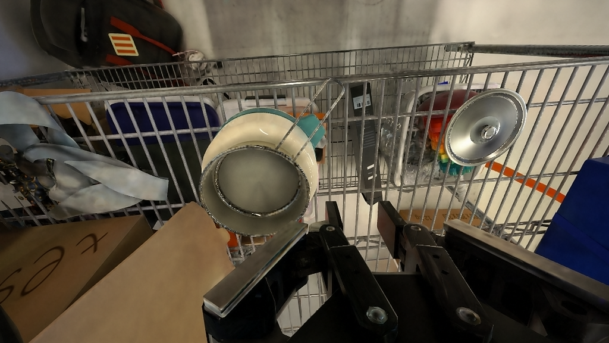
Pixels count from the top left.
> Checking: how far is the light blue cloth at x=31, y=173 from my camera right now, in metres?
The light blue cloth at x=31, y=173 sits about 0.270 m away.
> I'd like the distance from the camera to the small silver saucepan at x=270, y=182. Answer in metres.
It's 0.237 m away.
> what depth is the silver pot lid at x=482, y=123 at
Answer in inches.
Looks like 11.1 in.
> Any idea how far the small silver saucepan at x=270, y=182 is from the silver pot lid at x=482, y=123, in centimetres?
About 26.2 cm.
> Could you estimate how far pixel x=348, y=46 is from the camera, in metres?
I'd estimate 0.874 m.
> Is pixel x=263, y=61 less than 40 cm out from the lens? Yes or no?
No.
